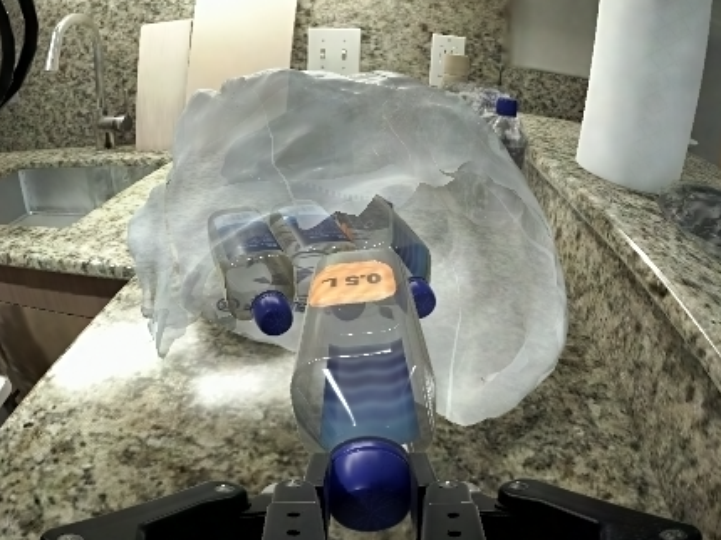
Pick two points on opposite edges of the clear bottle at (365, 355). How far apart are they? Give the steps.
Physical size ~ 5.6 cm
Endpoints: (295, 355), (429, 355)
Apparent size = 429 - 295 = 134 px
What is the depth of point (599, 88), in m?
0.438
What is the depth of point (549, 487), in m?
0.102
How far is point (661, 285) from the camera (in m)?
0.256
